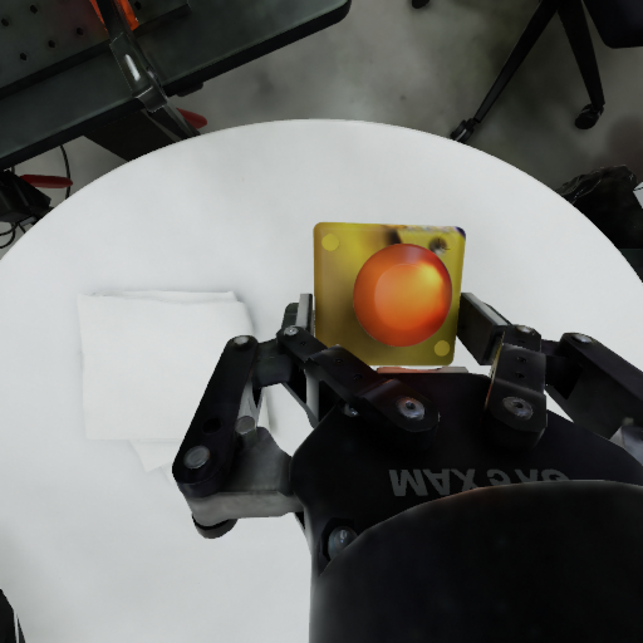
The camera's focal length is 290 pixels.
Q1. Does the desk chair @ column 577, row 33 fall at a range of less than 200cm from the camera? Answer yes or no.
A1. Yes.

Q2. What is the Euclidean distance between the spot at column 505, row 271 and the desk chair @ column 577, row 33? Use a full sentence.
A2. The distance of the spot at column 505, row 271 from the desk chair @ column 577, row 33 is about 103.9cm.

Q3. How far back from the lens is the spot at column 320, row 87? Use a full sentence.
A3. Relative to the camera, the spot at column 320, row 87 sits at a depth of 92.3cm.

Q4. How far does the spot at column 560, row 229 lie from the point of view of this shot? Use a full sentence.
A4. The z-distance from the camera to the spot at column 560, row 229 is 29.6cm.

